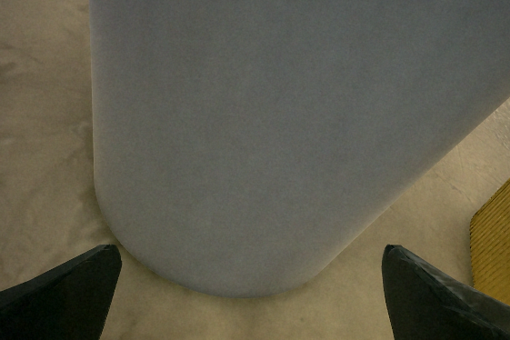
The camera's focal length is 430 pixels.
The gripper needs to line up with the point at <283, 111>; what side-to-side move does that take? Answer in a sentence.
Answer:
Measured left/right from the fingertips, the point at <283, 111> sits 1.2 cm to the right.
Along the approach axis only, how far from the fingertips to the point at <283, 111>? Answer in a sentence.
Answer:
Measured along the approach axis, the fingertips are short of the point at <283, 111> by 3.4 cm.
Where along the depth axis is the point at <266, 277>, counting from the camera? Answer in a sentence.
Answer:
The point at <266, 277> has a depth from the camera of 25.3 cm.
